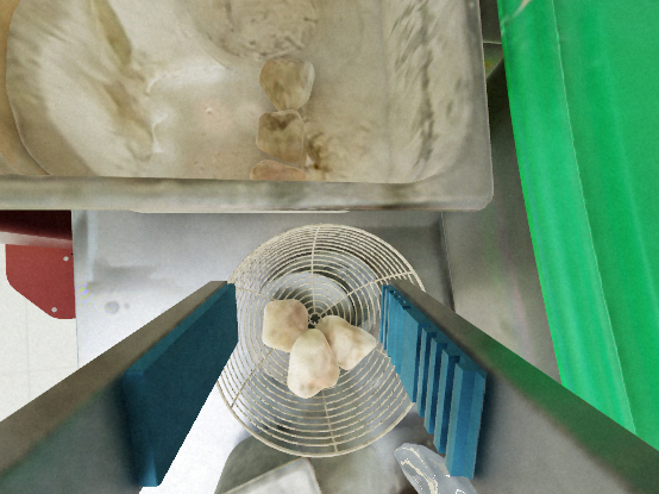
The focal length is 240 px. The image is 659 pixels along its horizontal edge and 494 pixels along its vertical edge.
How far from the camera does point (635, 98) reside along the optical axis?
185 millimetres

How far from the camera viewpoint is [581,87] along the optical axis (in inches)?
7.09

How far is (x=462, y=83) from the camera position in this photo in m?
0.167

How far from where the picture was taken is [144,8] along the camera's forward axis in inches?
8.11

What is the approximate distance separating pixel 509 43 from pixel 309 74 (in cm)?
15.0

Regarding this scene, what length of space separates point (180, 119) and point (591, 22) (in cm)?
31.2

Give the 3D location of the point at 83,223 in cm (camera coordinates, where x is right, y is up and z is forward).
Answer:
(-24.7, 2.3, 22.3)

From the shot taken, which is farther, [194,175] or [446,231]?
[446,231]

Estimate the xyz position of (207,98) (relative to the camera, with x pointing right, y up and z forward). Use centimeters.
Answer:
(-11.4, 13.5, 21.7)

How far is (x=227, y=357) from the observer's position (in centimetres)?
7.1

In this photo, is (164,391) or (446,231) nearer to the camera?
(164,391)

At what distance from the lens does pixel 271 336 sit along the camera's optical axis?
201 millimetres

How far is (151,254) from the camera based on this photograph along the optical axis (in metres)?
0.235

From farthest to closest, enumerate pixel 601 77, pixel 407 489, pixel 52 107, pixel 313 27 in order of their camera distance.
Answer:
pixel 407 489 → pixel 313 27 → pixel 601 77 → pixel 52 107

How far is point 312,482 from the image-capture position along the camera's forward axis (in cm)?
16.2

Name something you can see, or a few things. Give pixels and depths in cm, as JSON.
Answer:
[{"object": "round wire basket", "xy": [239, 420], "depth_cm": 15.4}]

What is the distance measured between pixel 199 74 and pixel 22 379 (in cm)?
138.1

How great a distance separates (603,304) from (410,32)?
0.240 meters
